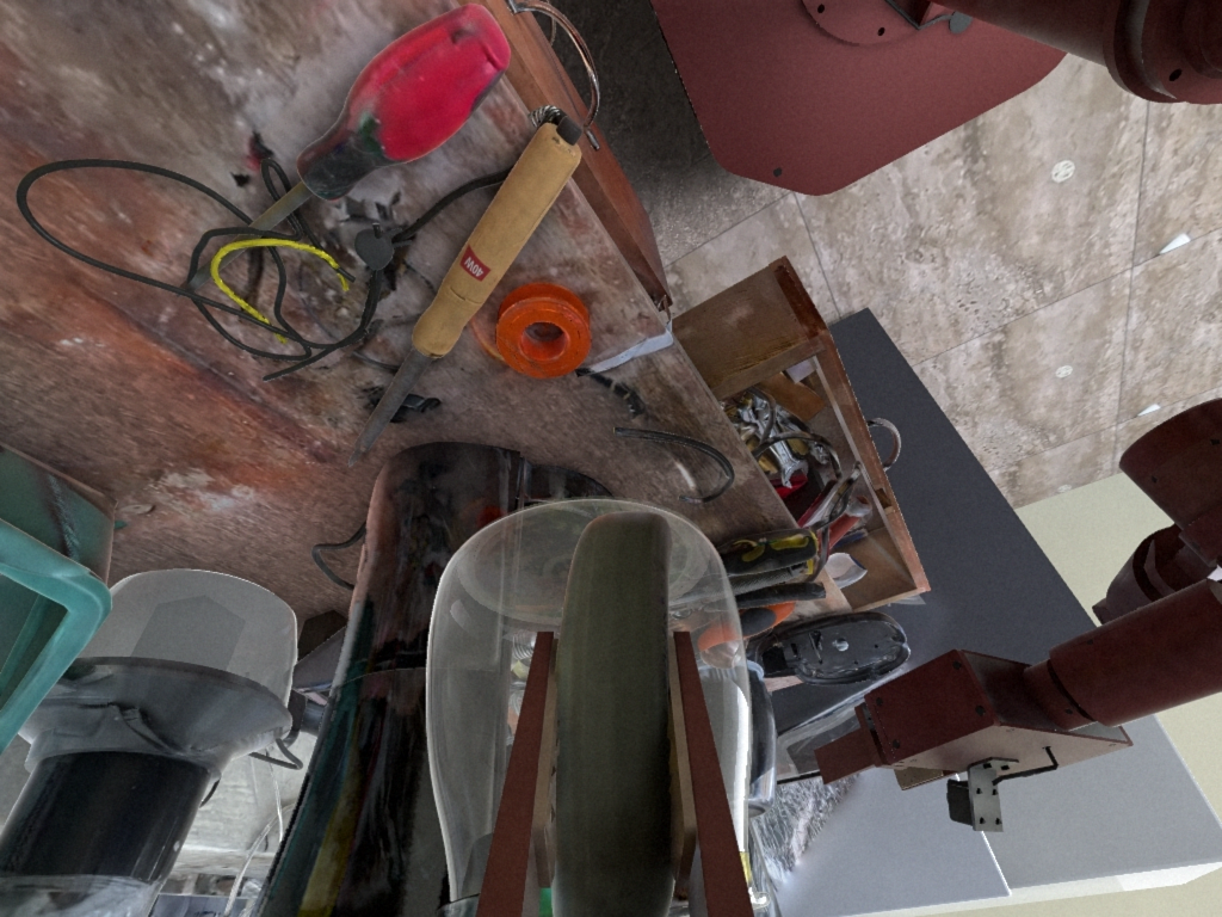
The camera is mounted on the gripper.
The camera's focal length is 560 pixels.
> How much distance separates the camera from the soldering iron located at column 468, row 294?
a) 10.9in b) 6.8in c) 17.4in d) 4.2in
a
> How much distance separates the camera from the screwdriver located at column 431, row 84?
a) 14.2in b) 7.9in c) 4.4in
b
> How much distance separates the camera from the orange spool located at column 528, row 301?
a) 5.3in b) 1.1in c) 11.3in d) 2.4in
c
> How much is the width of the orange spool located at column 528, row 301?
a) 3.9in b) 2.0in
b
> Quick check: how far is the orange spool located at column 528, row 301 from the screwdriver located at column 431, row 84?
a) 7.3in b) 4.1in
b
